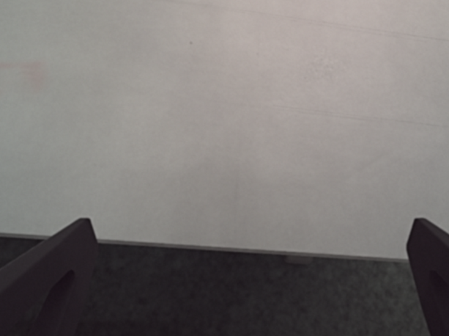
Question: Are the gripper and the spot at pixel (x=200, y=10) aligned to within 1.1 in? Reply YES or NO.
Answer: NO

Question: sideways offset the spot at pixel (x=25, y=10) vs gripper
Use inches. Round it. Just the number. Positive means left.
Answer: 7

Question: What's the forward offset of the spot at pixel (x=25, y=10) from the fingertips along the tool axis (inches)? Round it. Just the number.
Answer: 8

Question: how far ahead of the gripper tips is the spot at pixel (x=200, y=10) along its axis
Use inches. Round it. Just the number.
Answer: 9

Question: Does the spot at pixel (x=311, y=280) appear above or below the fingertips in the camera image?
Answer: below

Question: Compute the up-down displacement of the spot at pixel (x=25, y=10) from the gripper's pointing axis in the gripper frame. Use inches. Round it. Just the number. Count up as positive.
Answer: 1

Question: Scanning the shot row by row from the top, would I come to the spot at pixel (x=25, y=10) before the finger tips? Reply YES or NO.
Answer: YES

